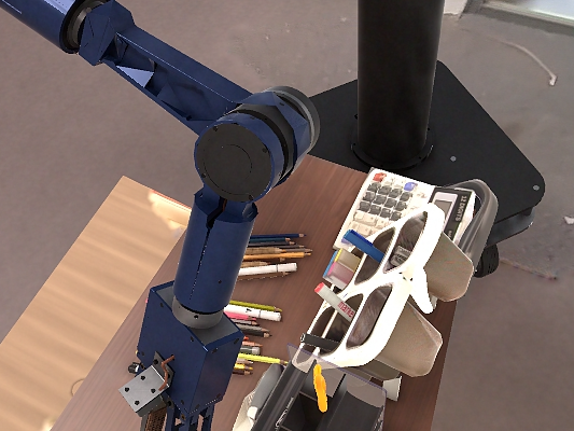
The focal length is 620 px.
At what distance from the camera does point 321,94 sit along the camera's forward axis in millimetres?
1584

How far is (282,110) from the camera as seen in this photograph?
17.99 inches

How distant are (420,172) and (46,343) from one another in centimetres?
86.4

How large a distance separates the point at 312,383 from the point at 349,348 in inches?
3.04

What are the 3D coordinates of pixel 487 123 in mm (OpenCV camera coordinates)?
(475, -218, 1480)

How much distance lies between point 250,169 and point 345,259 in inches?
17.12

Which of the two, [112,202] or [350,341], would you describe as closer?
[350,341]

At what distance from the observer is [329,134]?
150.6cm

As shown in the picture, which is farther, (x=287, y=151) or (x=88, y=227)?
(x=88, y=227)

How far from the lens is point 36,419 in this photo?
3.634 feet

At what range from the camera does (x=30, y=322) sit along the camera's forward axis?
1.22m

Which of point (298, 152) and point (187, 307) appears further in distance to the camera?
point (187, 307)

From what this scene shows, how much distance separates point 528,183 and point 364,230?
0.61m

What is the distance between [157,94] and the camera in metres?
0.48

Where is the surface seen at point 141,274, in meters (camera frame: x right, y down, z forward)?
(-0.293, 0.118, 1.259)

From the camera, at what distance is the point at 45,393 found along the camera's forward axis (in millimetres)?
1134

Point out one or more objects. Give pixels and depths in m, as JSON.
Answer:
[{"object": "orange scissors", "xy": [317, 370], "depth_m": 0.662}]

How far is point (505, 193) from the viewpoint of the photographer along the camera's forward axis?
1.36 meters
